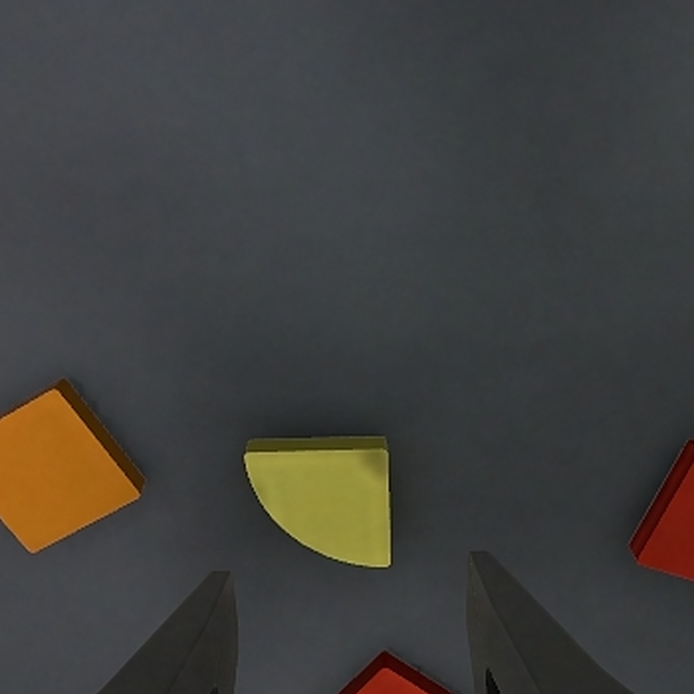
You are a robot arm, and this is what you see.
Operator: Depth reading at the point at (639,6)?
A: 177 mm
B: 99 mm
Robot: B: 99 mm
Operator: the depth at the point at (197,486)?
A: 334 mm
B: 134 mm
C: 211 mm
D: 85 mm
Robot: B: 134 mm
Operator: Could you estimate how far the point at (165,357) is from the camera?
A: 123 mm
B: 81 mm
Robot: A: 123 mm
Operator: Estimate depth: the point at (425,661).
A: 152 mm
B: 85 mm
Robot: A: 152 mm
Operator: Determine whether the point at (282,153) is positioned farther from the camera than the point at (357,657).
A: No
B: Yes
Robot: A: No
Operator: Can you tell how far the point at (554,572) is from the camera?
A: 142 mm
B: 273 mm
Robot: A: 142 mm
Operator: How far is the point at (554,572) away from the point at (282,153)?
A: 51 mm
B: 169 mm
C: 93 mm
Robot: C: 93 mm
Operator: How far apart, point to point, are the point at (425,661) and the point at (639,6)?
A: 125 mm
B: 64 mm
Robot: A: 125 mm
